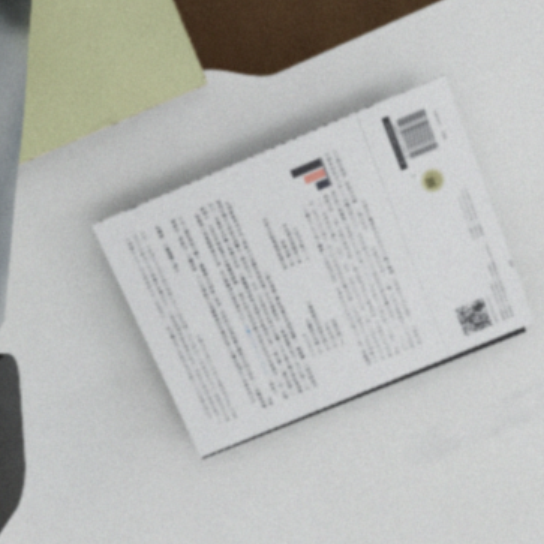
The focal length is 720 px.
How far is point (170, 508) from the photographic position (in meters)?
0.586

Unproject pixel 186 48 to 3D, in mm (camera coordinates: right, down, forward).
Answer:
(-60, -156, 504)

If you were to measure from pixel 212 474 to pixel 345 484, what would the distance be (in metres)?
0.108

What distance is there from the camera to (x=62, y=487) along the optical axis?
58.0 centimetres

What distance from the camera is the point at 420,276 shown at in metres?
0.500

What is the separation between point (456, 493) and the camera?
0.590 meters

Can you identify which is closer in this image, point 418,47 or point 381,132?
point 381,132

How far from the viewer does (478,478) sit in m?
0.588

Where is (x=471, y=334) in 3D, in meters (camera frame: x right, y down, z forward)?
(0.140, 0.044, 0.509)

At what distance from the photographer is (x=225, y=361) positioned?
0.508m

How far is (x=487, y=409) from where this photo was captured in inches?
22.72

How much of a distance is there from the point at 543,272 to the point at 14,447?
1.705 ft

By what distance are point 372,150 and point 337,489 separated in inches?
10.92

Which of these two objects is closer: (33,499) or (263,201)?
(263,201)

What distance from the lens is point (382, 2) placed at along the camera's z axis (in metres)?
1.189

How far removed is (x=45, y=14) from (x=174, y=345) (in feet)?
0.806

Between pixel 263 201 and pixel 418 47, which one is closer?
pixel 263 201
